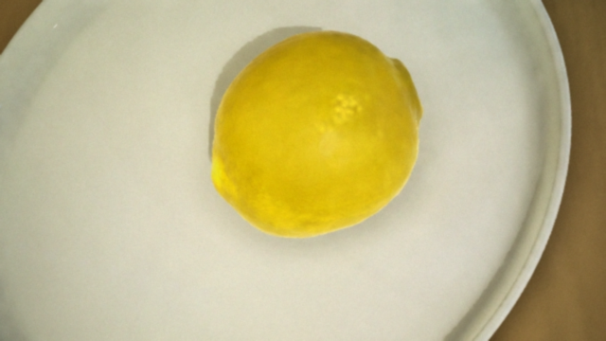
**What's the distance from my viewpoint to the yellow lemon? Answer in millimeters.**
It's about 253 mm away.

**Could you tell me the width of the yellow lemon? Answer in millimeters.**
It's about 69 mm across.

